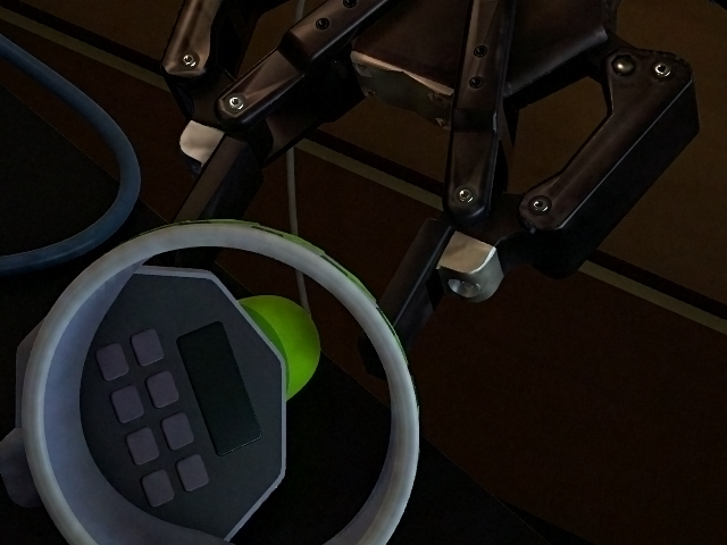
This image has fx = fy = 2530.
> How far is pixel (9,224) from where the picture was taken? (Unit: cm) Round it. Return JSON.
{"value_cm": 70}
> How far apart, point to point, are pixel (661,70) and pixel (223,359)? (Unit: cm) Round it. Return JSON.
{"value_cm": 13}
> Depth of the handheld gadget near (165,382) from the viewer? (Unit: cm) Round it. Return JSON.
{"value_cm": 59}
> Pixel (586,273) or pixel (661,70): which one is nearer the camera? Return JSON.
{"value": "pixel (661,70)"}
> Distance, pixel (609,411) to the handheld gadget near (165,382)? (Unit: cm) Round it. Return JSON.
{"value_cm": 86}
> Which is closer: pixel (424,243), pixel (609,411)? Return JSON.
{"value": "pixel (424,243)"}
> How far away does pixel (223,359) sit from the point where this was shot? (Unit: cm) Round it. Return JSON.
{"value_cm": 60}
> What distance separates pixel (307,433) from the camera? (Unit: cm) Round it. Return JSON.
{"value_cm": 64}
